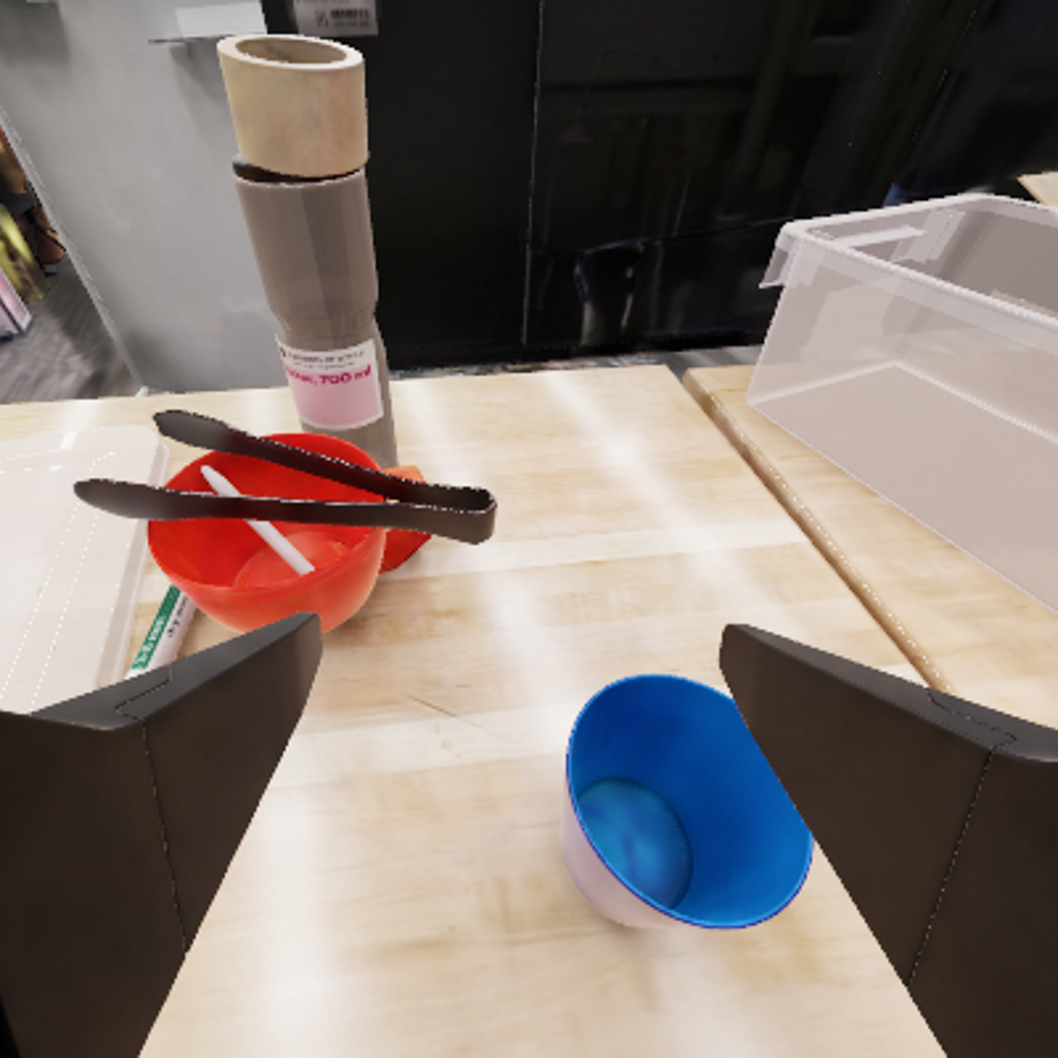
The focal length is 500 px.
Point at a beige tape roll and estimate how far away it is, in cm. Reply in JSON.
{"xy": [316, 80], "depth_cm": 21.9}
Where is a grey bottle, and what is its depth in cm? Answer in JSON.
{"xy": [313, 260], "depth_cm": 27.7}
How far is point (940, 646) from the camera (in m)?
0.321
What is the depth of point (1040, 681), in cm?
30.4
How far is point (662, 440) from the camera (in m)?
0.477
